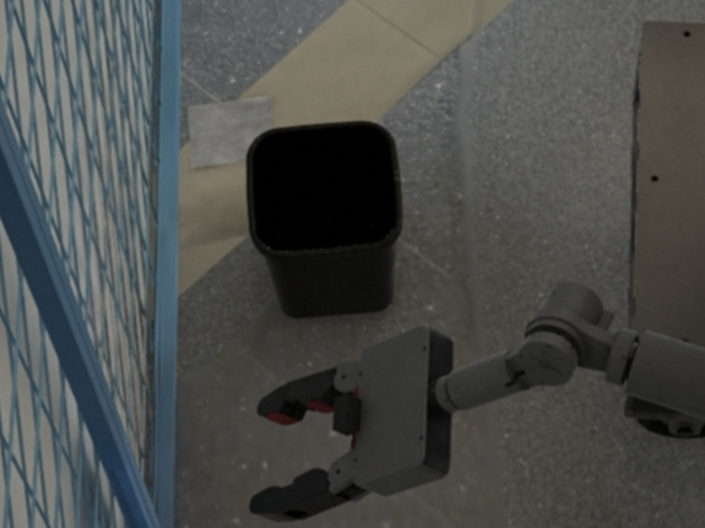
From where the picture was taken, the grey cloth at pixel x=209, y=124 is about 9.8 ft away.
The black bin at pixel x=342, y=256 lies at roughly 8.5 ft from the camera.
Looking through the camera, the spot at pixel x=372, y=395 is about 7.0 ft away.
